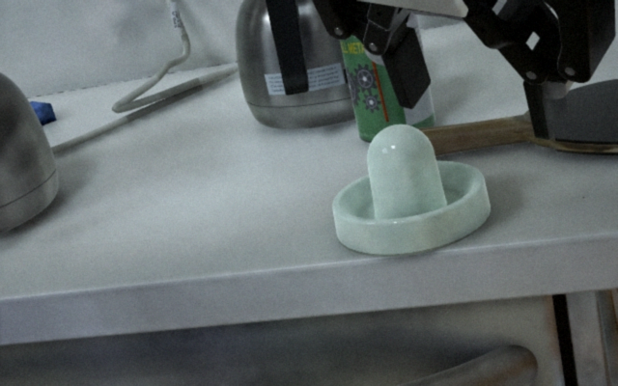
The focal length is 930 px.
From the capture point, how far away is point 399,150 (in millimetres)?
572

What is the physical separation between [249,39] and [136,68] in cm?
42.9

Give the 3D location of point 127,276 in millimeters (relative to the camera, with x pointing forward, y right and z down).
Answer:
(626, -123, 57)

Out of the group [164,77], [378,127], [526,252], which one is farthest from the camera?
[164,77]

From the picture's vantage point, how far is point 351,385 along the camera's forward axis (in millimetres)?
622

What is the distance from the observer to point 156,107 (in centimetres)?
104.2

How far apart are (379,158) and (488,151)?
0.15m

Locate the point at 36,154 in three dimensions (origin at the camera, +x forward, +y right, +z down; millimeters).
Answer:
(780, -230, -32)

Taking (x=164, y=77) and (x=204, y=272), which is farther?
(x=164, y=77)

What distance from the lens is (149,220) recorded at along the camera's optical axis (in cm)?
71.9

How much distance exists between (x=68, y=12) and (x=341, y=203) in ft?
2.43

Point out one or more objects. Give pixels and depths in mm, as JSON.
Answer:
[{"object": "white cable", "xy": [194, 86], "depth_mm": 1075}]

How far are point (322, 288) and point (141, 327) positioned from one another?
132 mm

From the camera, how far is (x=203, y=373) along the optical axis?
0.64 meters

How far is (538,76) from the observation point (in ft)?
1.27

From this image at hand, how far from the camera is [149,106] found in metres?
1.04

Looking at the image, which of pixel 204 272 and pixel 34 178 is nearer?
pixel 204 272

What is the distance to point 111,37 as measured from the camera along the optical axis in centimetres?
122.0
